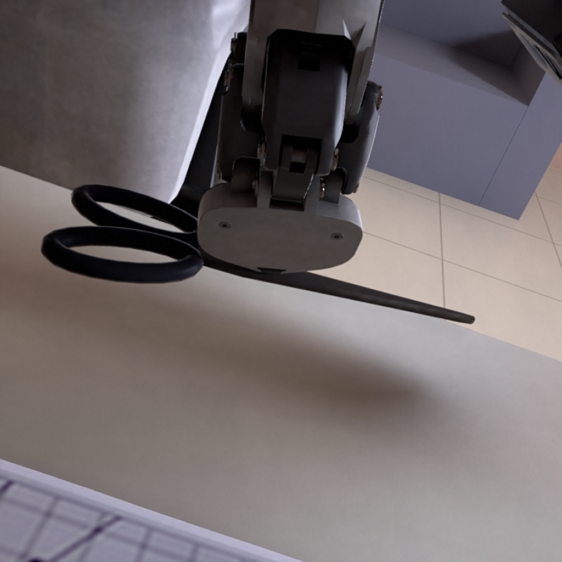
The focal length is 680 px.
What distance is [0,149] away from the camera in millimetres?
441

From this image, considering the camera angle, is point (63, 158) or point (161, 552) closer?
point (161, 552)

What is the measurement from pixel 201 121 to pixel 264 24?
0.795 ft

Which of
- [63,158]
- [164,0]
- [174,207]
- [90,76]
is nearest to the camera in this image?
[174,207]

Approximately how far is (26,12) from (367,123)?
24.4 cm

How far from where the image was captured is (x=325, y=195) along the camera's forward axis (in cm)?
23.7

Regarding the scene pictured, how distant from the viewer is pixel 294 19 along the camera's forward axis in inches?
7.33

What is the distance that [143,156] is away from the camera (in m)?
0.425

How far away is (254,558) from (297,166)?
0.121 m

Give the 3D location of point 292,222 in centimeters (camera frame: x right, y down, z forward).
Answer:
(0.4, -2.0, 23.4)

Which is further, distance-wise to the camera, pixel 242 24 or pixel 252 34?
pixel 242 24

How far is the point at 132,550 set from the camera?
13.3cm

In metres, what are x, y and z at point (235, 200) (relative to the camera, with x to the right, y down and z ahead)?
(-0.016, -0.028, 0.231)

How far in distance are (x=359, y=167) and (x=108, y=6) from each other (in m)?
0.208

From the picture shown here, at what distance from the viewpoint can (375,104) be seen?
21.4cm

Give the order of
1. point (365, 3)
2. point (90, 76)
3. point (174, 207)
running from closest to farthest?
point (365, 3), point (174, 207), point (90, 76)

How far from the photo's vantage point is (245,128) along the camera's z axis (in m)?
0.215

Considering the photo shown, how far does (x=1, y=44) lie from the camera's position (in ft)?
1.263

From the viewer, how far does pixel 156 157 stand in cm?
42.6

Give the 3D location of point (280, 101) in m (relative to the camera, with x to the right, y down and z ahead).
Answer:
(0.000, -0.052, 0.196)

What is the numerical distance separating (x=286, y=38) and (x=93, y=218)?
0.114 metres

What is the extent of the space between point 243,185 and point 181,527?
0.123 m

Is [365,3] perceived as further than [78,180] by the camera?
No
